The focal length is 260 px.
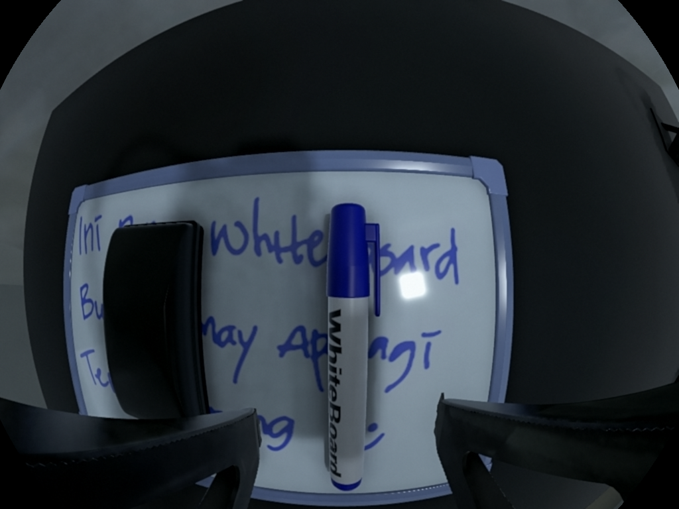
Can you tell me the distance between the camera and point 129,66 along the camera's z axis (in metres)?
0.146

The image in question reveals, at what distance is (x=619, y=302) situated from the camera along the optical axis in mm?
118

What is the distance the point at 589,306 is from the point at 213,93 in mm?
296

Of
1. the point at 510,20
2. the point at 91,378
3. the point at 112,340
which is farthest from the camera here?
the point at 510,20

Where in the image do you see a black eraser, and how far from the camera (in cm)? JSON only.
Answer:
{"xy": [146, 362], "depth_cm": 8.5}

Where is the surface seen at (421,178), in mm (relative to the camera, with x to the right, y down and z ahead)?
(40, -37, 120)

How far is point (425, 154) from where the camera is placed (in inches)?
4.73

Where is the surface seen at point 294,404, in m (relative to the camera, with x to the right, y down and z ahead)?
(-0.021, 0.072, 0.109)

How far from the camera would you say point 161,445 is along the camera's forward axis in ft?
0.068

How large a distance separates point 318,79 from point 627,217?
11.00 inches

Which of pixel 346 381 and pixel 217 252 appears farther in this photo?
pixel 217 252

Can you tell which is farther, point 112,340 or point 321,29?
point 321,29

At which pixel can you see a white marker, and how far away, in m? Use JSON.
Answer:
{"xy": [355, 317], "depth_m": 0.095}

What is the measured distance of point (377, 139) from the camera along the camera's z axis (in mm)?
131

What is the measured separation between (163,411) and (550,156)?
0.899 ft

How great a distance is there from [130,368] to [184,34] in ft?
0.880

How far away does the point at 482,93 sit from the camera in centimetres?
13.6

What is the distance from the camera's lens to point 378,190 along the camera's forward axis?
0.120 m

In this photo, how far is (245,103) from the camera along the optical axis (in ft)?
0.443
